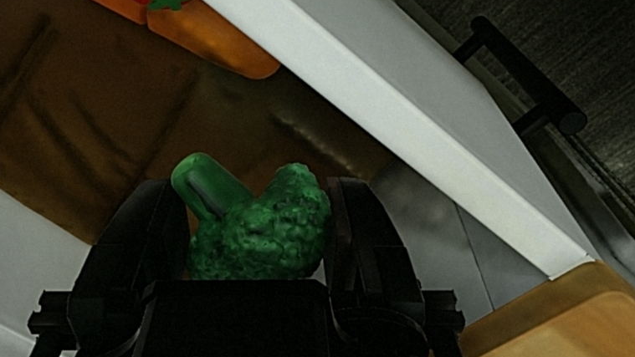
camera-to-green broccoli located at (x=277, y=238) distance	118 mm
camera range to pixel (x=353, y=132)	230 mm
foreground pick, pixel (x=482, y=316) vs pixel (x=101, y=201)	pixel (x=482, y=316)
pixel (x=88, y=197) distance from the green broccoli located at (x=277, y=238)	131 mm
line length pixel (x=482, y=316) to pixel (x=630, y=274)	183 mm
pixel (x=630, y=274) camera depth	281 mm
